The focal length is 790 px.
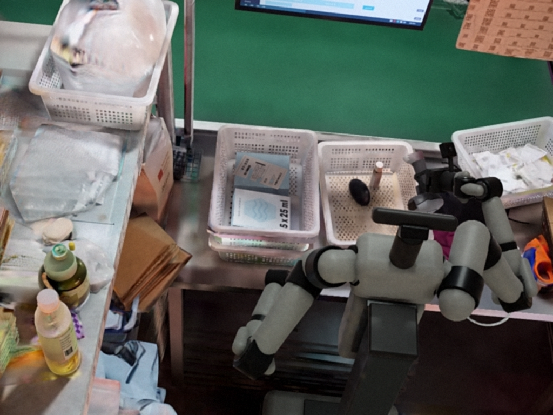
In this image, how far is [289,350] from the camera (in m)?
2.697

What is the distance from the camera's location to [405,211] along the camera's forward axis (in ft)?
5.402

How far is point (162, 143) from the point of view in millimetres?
2289

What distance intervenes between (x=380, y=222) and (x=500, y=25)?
2.785 ft

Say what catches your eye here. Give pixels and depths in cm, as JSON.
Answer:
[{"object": "whitish packaging", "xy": [87, 158], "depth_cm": 192.0}, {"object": "white scrap basket", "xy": [463, 161], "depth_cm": 261.9}]

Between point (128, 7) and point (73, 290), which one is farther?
point (128, 7)

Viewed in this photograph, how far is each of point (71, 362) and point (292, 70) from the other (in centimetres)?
166.2

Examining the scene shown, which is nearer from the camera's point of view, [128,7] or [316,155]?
[128,7]

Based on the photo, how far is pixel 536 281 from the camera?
234.9 cm

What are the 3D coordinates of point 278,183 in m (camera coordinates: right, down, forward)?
(0.007, -0.071, 2.383)

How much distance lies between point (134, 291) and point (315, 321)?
77.4cm

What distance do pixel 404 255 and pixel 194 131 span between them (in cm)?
118.3

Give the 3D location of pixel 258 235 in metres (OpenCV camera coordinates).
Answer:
(-0.050, 0.080, 2.228)

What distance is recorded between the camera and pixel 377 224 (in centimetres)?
244.5

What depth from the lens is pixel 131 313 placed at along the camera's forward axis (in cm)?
215.6

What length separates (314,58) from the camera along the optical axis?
9.787 ft

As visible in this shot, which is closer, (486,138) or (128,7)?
(128,7)

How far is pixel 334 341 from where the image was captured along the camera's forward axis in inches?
105.27
